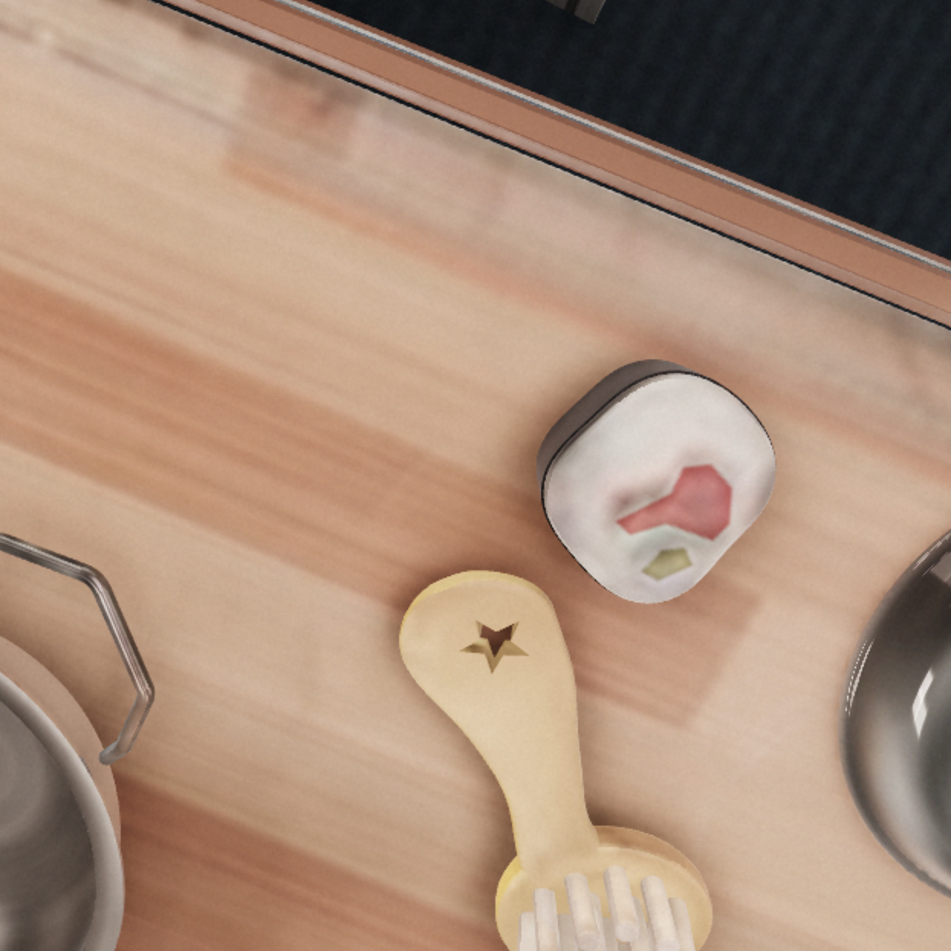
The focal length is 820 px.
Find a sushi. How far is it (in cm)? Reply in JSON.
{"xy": [679, 434], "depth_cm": 11.6}
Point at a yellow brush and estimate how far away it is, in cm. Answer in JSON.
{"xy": [558, 896], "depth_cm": 15.1}
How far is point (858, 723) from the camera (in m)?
0.146
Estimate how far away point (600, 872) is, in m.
0.147
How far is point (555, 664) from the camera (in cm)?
14.3
